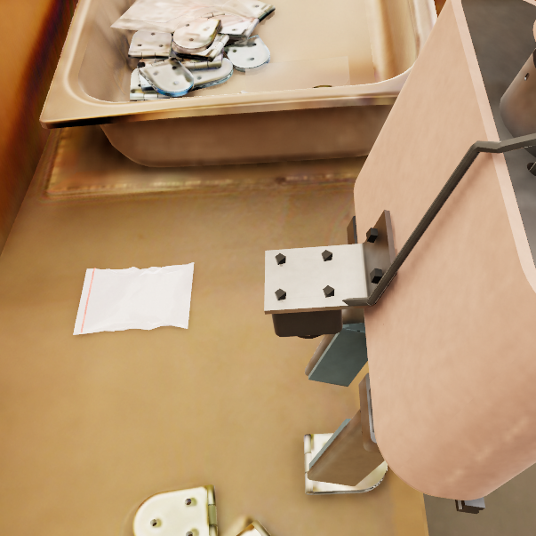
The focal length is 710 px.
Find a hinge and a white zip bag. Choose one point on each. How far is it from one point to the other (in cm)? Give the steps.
Hinge: at (200, 521), depth ≈ 35.8 cm
White zip bag: at (108, 299), depth ≈ 45.2 cm
Difference across the image ≈ 13.5 cm
Depth difference = 45.2 - 35.8 = 9.4 cm
Total distance = sqrt(difference across the image^2 + depth difference^2) = sqrt(13.5^2 + 9.4^2) = 16.5 cm
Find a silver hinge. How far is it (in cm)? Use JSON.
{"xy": [179, 78], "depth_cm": 55.8}
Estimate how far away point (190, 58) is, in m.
0.575
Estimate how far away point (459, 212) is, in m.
0.189
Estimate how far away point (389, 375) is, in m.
0.214
